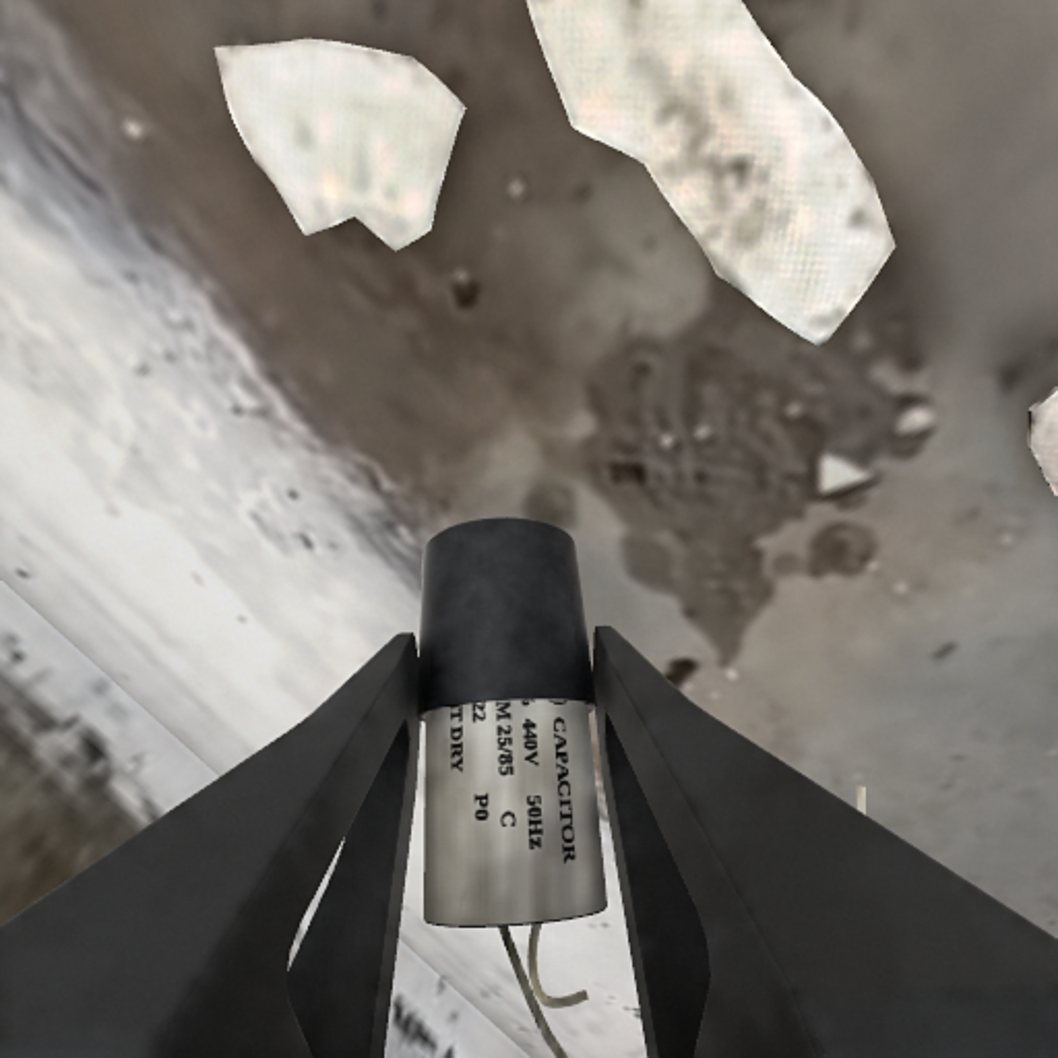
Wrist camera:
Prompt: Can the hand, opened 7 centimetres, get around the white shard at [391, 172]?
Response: yes

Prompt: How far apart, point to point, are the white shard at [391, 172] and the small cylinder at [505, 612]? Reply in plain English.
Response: Straight line: 8.1 centimetres.

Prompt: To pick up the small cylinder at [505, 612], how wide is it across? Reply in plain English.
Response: 2.7 centimetres wide.

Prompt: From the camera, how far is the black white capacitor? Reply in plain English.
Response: About 8.7 centimetres from the camera.

